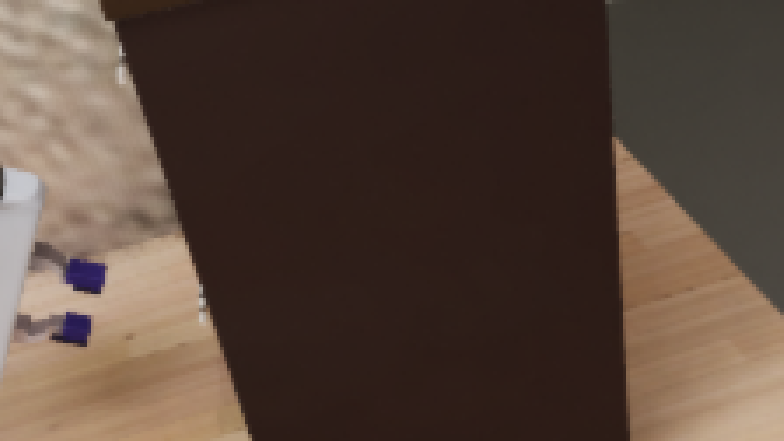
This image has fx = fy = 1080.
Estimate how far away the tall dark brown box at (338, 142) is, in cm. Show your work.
Actual span ≈ 26.1 cm
Opposite edges: (168, 183), (611, 77)
Apparent span = √((611 − 168)² + (183 − 77)²) = 456 px
Depth = focal length × actual span / apparent span = 1080 × 26.1 / 456 = 61.8 cm
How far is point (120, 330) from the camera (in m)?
1.079
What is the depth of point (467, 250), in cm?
67.2
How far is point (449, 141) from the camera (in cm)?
62.8
